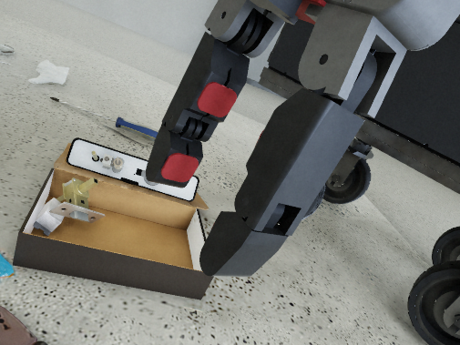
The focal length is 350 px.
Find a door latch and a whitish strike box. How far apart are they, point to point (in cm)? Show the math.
Door latch: at (75, 195), depth ~ 40.3 cm
Whitish strike box: at (52, 221), depth ~ 38.8 cm
Offset across the image ~ 3.6 cm
Depth offset = 40.3 - 38.8 = 1.5 cm
Distance = sqrt(offset across the image**2 + depth offset**2) = sqrt(3.6**2 + 1.5**2) = 3.9 cm
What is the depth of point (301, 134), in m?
0.200
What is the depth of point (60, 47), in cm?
117.0
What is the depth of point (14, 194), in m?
0.429
